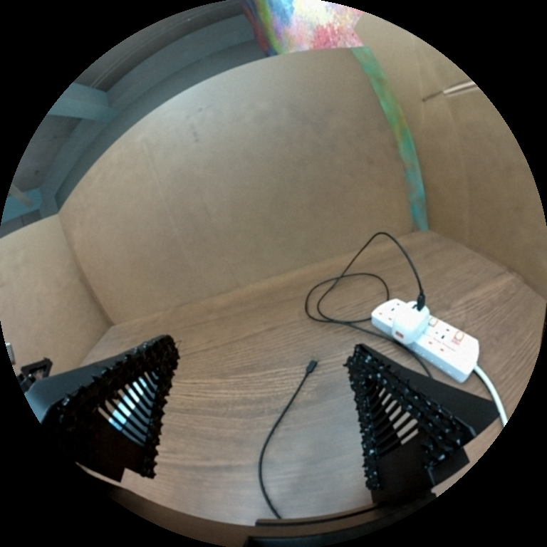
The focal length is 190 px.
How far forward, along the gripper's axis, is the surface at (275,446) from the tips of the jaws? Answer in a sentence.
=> Along the tool axis, the surface at (275,446) sits beyond the tool tip by 1 centimeter.
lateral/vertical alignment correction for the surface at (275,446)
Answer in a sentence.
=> Aligning the claw with the surface at (275,446) in the gripper frame takes 1 centimeter to the right and 20 centimeters down.
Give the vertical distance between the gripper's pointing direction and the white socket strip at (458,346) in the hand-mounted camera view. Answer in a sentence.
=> Relative to where the jaws point in the wrist view, the white socket strip is 8 centimeters down.
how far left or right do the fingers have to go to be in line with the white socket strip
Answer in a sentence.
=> The lateral shift required before the jaws line up with the white socket strip is 26 centimeters to the right.
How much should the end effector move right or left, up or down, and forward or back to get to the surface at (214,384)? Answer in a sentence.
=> Along the gripper's own axes, the surface at (214,384) is offset from the fingertips by 11 centimeters to the left, 24 centimeters down and 14 centimeters forward.
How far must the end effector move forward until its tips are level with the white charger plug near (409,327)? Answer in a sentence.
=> Along the tool axis, the white charger plug near (409,327) sits beyond the tool tip by 9 centimeters.
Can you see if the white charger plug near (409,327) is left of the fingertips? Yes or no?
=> no
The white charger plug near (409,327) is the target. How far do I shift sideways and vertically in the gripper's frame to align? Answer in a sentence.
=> Move the gripper 19 centimeters to the right and 7 centimeters down.
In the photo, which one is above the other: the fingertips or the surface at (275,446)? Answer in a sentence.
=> The fingertips appear above the surface at (275,446) in the photo.
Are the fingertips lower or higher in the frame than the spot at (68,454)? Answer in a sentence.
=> In the frame, the fingertips appear higher than the spot at (68,454).
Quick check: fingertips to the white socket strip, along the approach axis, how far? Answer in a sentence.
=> Depth-wise, along the approach, the white socket strip lies in front of the fingers by 5 centimeters.
